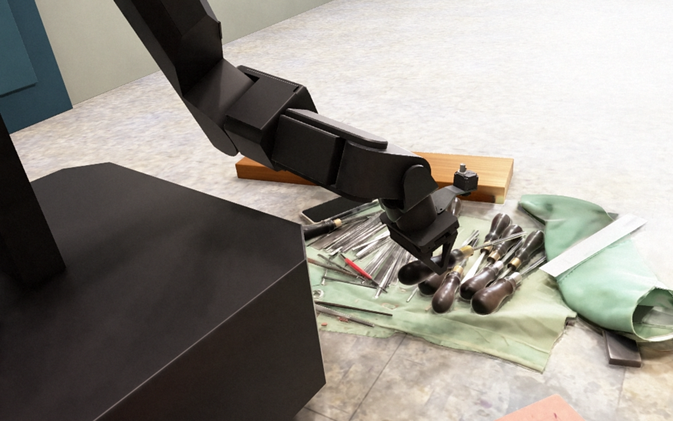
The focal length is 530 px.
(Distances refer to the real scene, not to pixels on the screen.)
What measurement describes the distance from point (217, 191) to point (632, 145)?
1.096 meters

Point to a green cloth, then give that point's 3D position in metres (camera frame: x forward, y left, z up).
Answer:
[594, 284], at (0.861, -0.418, -0.120)

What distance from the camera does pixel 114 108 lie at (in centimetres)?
223.1

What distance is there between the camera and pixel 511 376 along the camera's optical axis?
2.521 feet

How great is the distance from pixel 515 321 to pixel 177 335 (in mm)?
534

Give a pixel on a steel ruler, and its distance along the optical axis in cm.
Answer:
(555, 266), 93.0 cm

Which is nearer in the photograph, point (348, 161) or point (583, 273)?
point (348, 161)

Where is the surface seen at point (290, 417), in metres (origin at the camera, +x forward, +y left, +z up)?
(0.691, 0.059, -0.268)

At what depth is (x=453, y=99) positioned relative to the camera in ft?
6.118

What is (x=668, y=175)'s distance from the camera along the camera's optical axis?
48.58 inches

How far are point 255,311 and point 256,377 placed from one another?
0.086 meters

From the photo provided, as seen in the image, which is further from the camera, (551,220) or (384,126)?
(384,126)

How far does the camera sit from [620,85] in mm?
1812

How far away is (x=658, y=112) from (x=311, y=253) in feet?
3.837

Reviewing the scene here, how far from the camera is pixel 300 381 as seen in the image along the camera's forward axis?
2.258 feet

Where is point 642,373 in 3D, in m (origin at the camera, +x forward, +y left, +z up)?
(0.749, -0.430, -0.229)

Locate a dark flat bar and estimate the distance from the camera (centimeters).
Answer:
[627, 352], 76.8 centimeters

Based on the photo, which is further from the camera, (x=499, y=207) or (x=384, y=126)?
(x=384, y=126)

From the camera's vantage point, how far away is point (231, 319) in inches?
22.08

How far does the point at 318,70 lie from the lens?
95.52 inches
